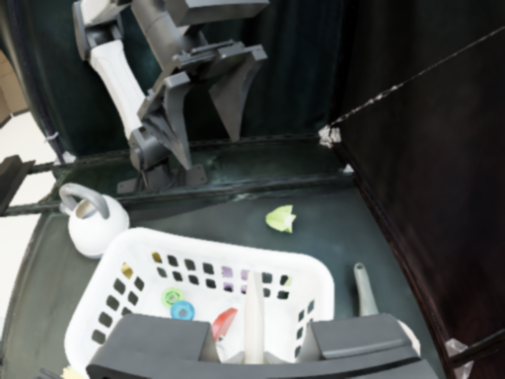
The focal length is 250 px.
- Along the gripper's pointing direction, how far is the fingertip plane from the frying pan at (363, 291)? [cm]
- Around 17.3 cm
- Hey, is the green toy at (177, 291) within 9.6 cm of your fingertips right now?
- No
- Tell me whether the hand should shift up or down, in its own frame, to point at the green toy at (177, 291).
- Down
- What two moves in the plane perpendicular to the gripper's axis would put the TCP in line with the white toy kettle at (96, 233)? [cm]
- 26.3 cm left, 2.4 cm down
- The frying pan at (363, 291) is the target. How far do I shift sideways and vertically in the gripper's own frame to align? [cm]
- 15.8 cm right, 8.5 cm down
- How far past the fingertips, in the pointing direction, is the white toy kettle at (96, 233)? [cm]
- Around 23.1 cm
